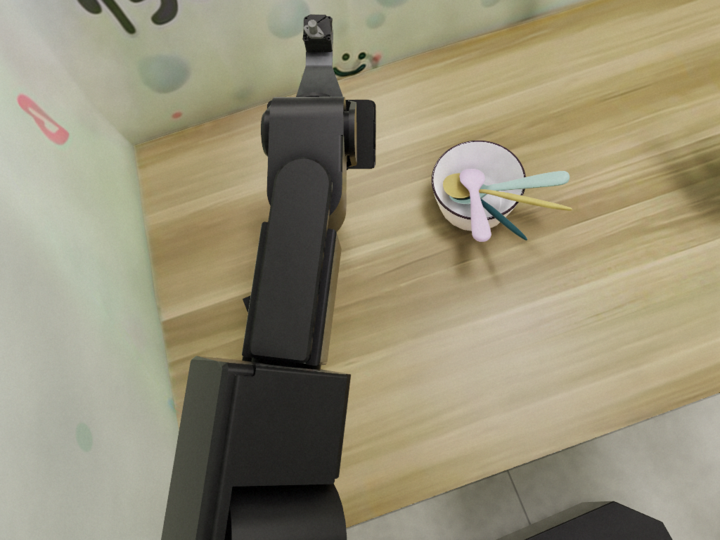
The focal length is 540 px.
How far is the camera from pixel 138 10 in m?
0.61

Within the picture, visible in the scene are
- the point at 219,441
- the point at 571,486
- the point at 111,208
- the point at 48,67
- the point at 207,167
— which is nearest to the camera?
the point at 219,441

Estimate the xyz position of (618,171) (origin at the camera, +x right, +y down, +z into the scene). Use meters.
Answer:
(0.347, -0.132, 0.728)

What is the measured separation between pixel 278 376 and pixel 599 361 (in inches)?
16.80

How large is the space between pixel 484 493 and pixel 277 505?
40.22 inches

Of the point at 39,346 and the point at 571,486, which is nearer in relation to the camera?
the point at 39,346

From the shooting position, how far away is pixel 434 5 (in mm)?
760

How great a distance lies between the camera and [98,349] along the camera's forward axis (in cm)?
53.1

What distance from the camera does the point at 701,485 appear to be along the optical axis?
4.016 feet

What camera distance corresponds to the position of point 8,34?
20.75 inches

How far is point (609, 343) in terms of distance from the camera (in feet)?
2.09

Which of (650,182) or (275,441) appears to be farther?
(650,182)

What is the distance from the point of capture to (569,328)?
64.9 cm

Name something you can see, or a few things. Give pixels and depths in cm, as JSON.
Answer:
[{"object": "mint green spoon", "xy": [529, 181], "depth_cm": 64.9}, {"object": "pink spoon", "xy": [475, 180], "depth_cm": 69.4}]

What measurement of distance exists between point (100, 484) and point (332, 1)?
61.5 cm

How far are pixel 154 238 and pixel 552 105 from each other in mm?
596

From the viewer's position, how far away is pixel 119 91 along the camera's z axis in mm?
707

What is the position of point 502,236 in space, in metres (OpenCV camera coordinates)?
(0.185, -0.043, 0.706)
